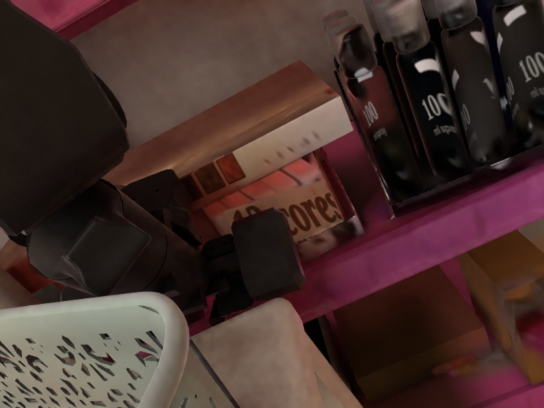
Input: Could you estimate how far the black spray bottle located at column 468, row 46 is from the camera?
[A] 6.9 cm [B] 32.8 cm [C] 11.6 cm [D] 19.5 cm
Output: B
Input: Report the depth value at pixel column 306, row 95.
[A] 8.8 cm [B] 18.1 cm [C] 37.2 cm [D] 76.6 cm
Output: C
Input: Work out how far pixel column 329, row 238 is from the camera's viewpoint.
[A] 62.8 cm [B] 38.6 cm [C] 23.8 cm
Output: B
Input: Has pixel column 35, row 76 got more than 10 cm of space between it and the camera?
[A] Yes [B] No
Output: A
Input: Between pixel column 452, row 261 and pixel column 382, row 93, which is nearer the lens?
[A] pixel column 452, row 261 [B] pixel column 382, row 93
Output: B
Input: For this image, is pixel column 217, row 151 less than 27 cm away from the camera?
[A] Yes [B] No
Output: B
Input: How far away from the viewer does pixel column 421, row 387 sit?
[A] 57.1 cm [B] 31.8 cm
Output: A
